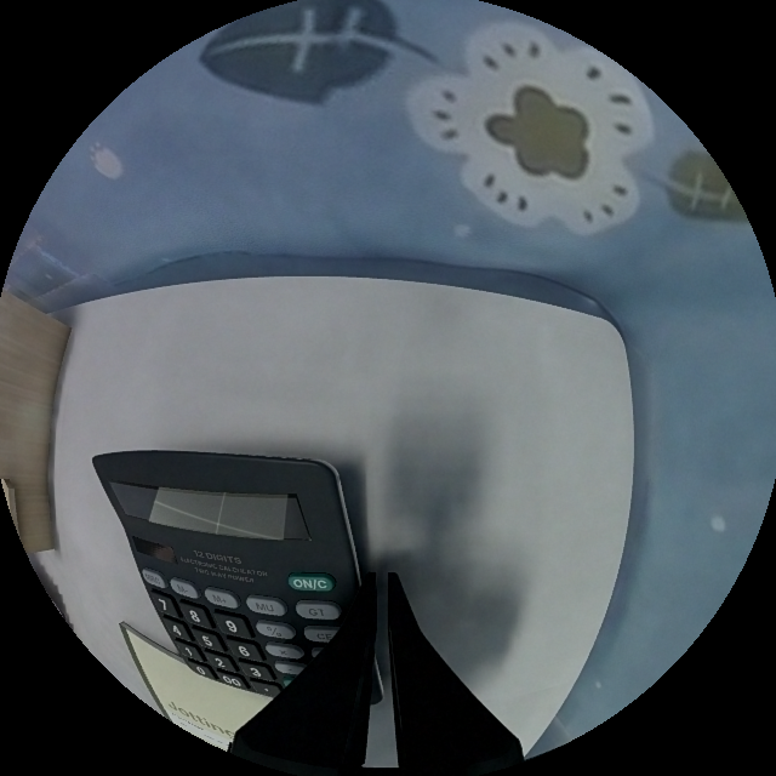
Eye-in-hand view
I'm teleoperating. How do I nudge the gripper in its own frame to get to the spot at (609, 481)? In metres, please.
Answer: right: 0.122 meters, up: 0.015 meters and forward: 0.027 meters
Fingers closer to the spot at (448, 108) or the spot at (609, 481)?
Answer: the spot at (609, 481)
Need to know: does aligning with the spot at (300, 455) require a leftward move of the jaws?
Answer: yes
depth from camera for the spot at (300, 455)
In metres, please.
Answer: around 0.112 meters
